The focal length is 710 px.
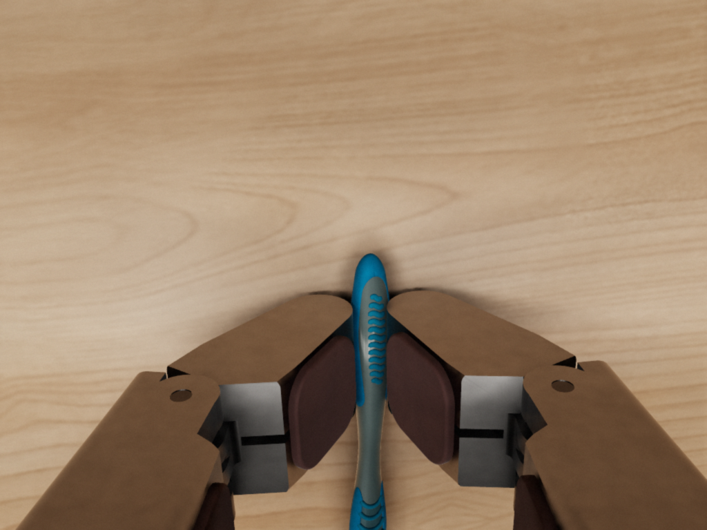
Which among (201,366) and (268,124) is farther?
(268,124)

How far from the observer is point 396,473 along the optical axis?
243 mm

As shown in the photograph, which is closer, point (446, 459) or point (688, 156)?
point (446, 459)

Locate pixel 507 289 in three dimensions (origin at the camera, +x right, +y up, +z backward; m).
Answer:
(0.047, -0.007, -0.215)

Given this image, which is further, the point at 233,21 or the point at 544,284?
the point at 544,284

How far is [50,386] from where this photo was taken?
0.227 metres

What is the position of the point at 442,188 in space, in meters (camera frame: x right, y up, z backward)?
(0.025, 0.022, -0.202)

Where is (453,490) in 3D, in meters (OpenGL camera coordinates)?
(0.035, -0.078, -0.246)

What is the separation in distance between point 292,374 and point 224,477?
28mm

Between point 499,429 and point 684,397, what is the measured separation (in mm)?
93

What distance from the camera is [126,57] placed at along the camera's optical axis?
186 millimetres

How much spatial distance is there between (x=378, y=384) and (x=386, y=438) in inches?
1.41

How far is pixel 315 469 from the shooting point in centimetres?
24.2

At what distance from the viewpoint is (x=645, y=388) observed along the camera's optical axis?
9.05 inches

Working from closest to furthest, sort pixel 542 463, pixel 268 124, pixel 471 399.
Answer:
pixel 542 463 → pixel 471 399 → pixel 268 124

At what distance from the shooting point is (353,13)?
18.2cm

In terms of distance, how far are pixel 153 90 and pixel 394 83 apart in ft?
0.212

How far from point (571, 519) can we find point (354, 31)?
0.127 meters

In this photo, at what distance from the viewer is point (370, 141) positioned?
0.196 meters

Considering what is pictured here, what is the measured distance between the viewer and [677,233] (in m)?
0.208

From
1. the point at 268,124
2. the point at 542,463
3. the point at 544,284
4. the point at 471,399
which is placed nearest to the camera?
the point at 542,463

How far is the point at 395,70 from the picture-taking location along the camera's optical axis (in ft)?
0.618

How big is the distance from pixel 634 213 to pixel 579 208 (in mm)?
16
